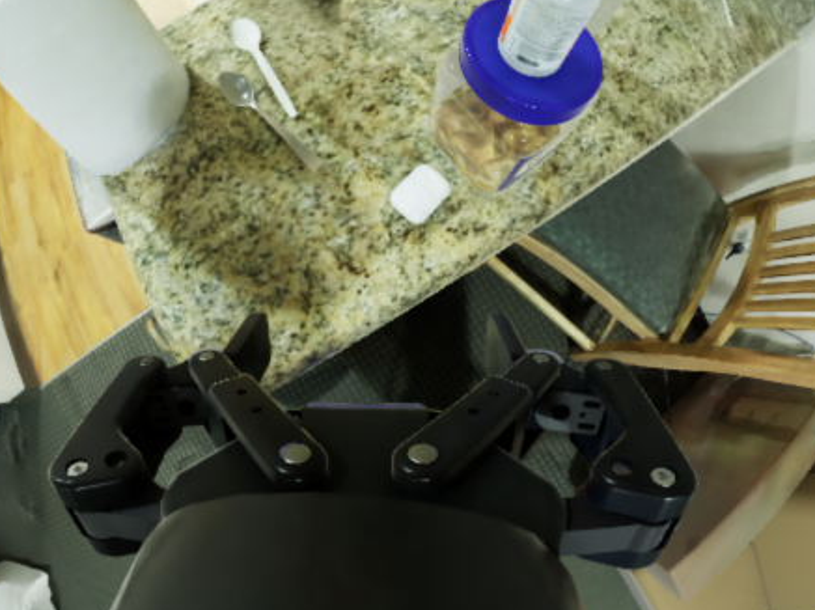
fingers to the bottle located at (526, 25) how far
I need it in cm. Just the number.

20

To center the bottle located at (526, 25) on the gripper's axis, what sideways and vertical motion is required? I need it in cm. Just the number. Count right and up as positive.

(+9, +15)

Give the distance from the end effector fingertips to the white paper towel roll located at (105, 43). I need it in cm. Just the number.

35

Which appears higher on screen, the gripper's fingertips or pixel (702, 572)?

the gripper's fingertips

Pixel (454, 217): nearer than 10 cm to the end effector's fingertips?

no

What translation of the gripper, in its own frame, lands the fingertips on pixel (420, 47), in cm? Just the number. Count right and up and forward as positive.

(+4, +18, +37)

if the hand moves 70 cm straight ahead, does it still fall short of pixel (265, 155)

no

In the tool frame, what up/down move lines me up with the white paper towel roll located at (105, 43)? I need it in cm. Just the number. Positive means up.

+18

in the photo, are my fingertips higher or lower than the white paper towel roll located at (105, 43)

lower

